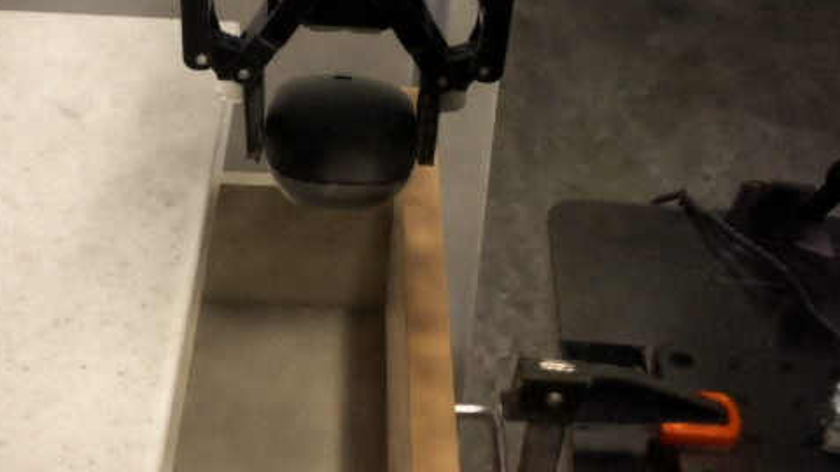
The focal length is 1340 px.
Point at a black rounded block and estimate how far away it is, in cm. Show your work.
Pixel: (361, 130)
Edge pixels: (264, 141), (416, 141)
Size in the image = 416 - 264 = 152 px
Real size ~ 6.7 cm
Distance = focal length * real size / size in the image = 1340 * 6.7 / 152 = 59.1 cm
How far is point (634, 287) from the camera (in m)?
0.723
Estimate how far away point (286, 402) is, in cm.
71.3
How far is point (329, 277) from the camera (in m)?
0.767
